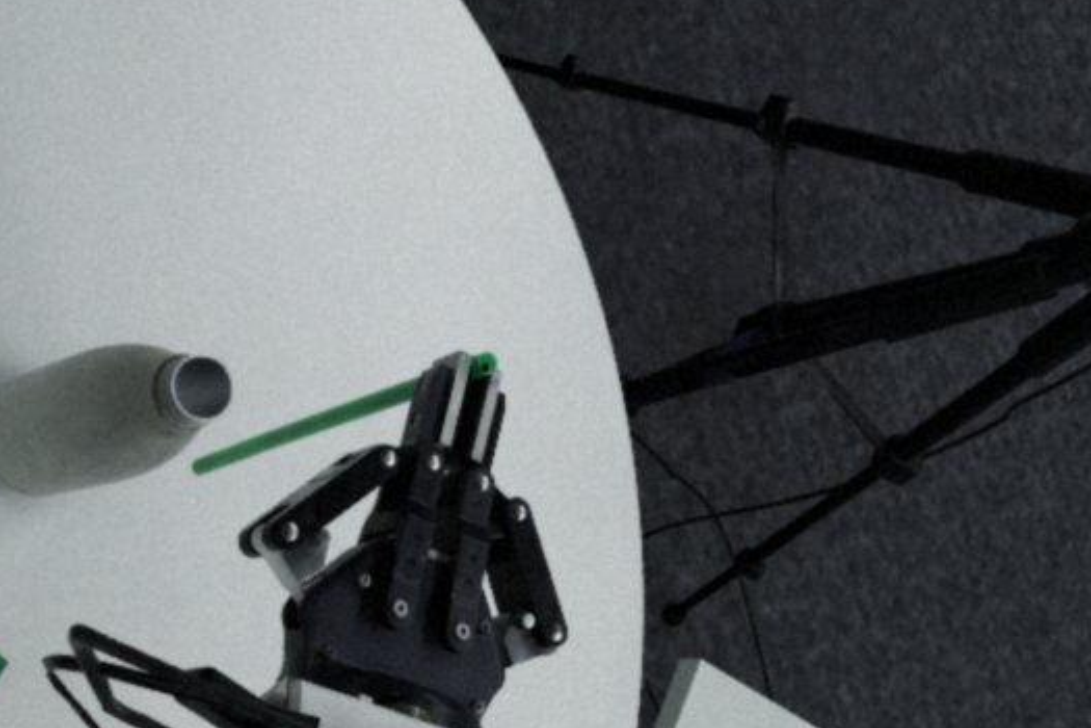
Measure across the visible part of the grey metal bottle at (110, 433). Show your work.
Physical span ≈ 6.8 cm
Opposite edges: (84, 351), (126, 480)
Apparent span = √((126 - 84)² + (480 - 351)²) = 136 px
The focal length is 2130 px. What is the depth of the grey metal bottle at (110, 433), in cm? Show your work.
Distance from the camera = focal length × physical span / apparent span = 2130 × 6.8 / 136 = 106.5 cm
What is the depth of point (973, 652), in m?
2.603
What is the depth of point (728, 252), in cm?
242.9
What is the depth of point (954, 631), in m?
2.588
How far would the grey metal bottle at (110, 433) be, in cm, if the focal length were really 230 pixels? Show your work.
Distance from the camera = focal length × physical span / apparent span = 230 × 6.8 / 136 = 11.5 cm
